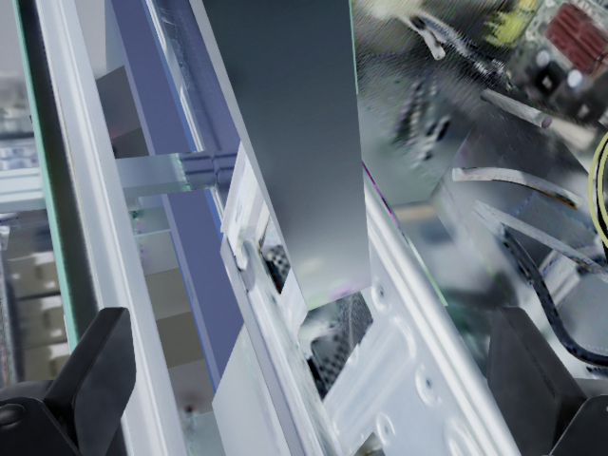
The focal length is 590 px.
Depth to the surface at (409, 432), please. Report lengths in mm.
Answer: 222
Next, the distance between the surface at (409, 432) and the surface at (379, 132). Report lengths in mm.
Answer: 180
Please report the distance between the lens and the surface at (522, 130). Report lengths in mm.
Answer: 335
